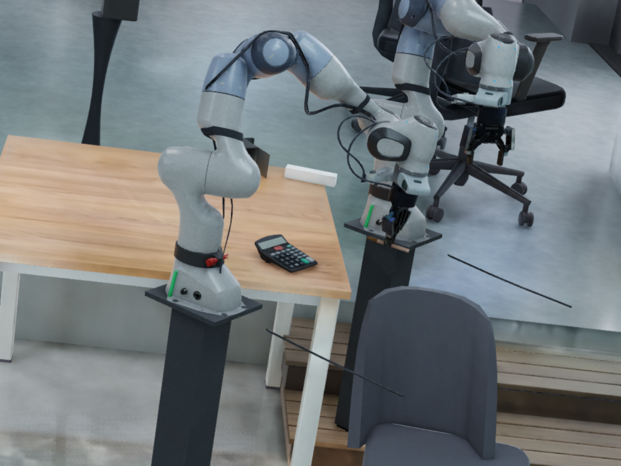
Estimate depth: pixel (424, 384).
410 cm
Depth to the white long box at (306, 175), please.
500 cm
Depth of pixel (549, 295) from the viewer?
577 cm
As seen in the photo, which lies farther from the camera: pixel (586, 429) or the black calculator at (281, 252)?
Pixel (586, 429)
